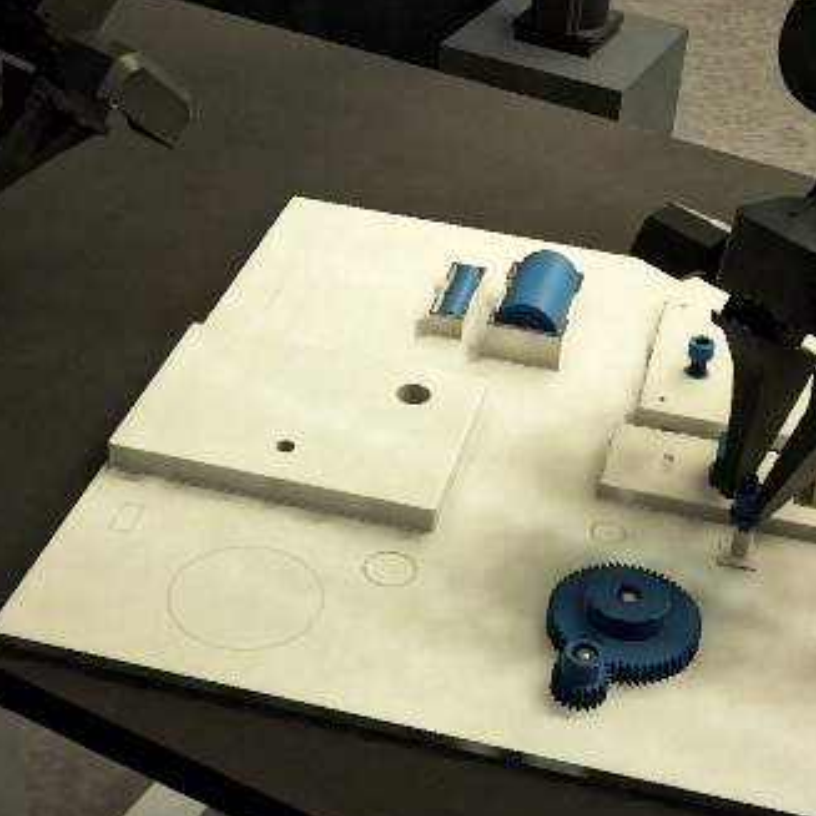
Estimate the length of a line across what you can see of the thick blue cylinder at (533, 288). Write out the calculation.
Physical size ≈ 3.3 cm
Edges: (512, 279), (571, 306)
Size in the image = √((571 − 512)² + (306 − 279)²) = 65 px
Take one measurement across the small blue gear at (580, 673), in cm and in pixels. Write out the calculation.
Physical size ≈ 2.6 cm
Edges: (575, 705), (586, 639)
Size in the image = √((586 − 575)² + (705 − 639)²) = 67 px
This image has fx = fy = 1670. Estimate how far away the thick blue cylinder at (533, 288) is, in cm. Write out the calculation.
Distance = focal length × physical size ÷ size in the image = 1670 × 3.3 ÷ 65 = 84.8 cm
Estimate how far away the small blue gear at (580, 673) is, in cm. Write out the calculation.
Distance = focal length × physical size ÷ size in the image = 1670 × 2.6 ÷ 67 = 64.8 cm
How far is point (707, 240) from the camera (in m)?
0.699
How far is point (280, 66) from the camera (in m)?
1.136
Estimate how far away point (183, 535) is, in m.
0.709
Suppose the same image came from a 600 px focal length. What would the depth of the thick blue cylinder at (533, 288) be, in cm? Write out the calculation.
Distance = focal length × physical size ÷ size in the image = 600 × 3.3 ÷ 65 = 30.5 cm
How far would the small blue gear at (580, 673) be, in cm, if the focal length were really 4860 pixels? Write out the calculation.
Distance = focal length × physical size ÷ size in the image = 4860 × 2.6 ÷ 67 = 188.6 cm
